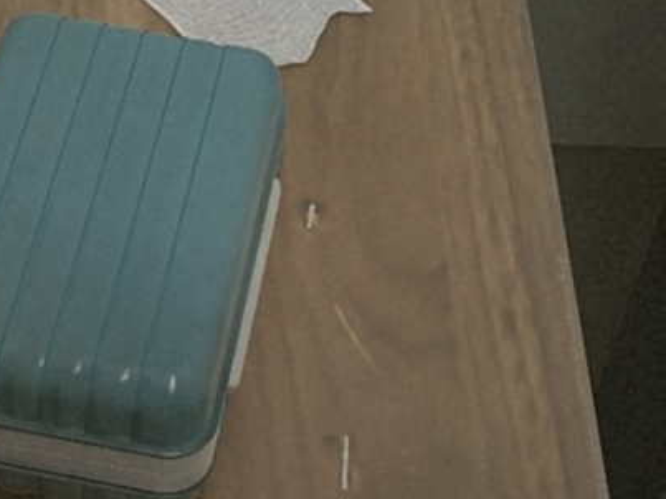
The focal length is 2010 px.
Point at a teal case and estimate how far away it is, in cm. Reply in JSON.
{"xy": [73, 311], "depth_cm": 42.9}
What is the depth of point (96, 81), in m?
0.47
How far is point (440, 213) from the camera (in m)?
0.52
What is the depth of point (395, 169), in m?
0.53
